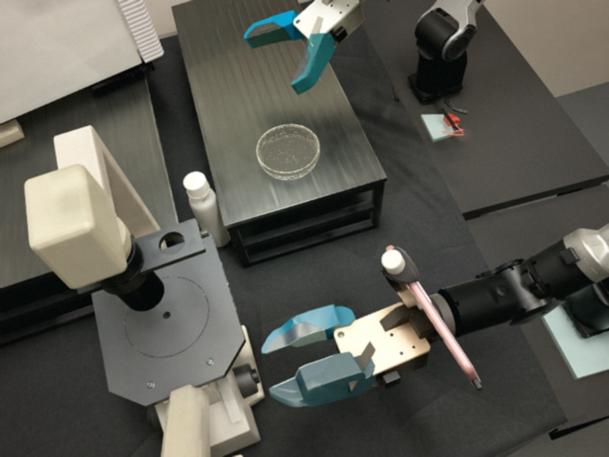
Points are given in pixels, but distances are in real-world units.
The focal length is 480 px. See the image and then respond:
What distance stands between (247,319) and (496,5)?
4.200ft

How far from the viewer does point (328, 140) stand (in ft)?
2.620

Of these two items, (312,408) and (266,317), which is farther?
(266,317)

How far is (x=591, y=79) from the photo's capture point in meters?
1.961

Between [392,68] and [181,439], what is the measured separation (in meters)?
0.912

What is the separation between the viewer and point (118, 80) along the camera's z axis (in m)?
0.879

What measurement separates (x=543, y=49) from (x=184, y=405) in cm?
175.4

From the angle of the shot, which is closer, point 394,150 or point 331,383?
point 331,383

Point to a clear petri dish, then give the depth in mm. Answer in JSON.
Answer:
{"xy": [283, 152], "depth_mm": 763}

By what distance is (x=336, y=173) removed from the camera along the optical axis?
76.2 centimetres

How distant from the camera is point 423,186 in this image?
0.918 m

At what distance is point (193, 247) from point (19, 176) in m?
0.478

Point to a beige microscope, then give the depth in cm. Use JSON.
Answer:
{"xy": [165, 320], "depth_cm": 61.6}

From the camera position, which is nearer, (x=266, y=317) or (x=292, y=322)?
(x=292, y=322)

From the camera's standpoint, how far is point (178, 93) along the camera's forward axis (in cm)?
110.5

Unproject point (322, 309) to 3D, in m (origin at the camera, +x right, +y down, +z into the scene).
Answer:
(0.021, 0.094, 0.556)

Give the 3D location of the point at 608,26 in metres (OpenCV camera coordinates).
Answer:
(1.090, -0.723, 1.726)

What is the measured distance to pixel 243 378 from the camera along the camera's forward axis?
26.40 inches

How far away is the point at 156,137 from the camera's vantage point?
31.86 inches
